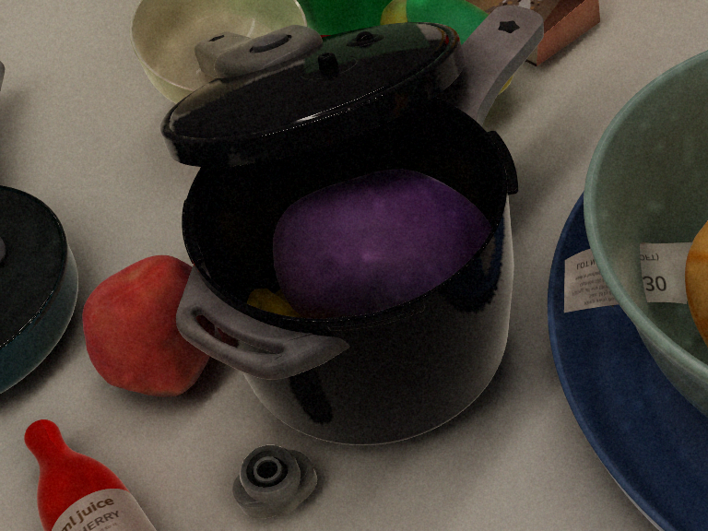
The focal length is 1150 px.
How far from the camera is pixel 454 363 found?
1.295 ft

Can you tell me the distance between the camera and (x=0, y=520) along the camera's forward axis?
431 mm

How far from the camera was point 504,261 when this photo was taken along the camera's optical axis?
1.296 feet

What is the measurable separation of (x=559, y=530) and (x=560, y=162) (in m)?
0.180

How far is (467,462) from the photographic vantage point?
1.369 ft

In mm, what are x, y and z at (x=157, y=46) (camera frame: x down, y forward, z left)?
(-105, 551, 94)

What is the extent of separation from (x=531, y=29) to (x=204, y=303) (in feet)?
0.588

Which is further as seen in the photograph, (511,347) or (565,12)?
(565,12)

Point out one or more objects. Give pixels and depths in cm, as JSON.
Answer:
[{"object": "teal pan", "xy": [41, 346], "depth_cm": 46.4}, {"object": "black lid", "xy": [343, 93], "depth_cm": 40.4}, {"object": "small grey knob", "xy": [275, 468], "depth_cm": 41.4}]

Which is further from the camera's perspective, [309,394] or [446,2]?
[446,2]

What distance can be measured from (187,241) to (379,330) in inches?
3.01

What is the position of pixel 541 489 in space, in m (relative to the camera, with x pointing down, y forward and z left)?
(0.079, 0.406, -0.066)

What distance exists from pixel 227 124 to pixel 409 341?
0.347 feet

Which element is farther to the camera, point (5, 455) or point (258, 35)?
point (258, 35)

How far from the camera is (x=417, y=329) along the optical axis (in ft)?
1.220

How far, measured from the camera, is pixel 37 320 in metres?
0.457

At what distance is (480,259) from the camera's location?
0.373m

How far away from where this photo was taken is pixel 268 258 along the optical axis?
47.2cm
